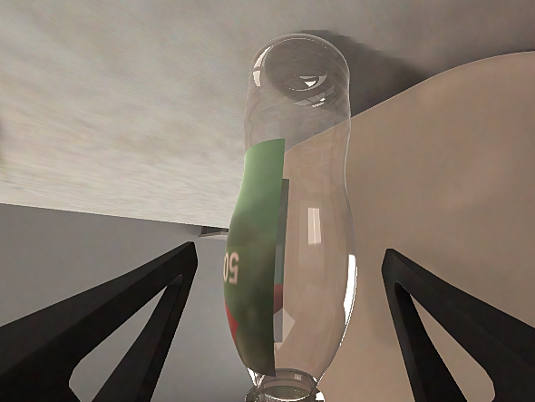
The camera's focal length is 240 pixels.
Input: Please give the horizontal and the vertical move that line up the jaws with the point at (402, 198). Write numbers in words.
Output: right: sixty-five millimetres, up: eleven millimetres
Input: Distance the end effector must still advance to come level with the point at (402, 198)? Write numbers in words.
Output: thirty-five millimetres
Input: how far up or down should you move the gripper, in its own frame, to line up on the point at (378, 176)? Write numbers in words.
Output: up: sixteen millimetres
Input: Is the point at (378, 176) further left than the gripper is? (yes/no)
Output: no
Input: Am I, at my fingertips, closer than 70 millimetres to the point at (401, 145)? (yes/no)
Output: no
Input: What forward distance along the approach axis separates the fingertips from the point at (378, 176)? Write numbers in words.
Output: fifty-five millimetres
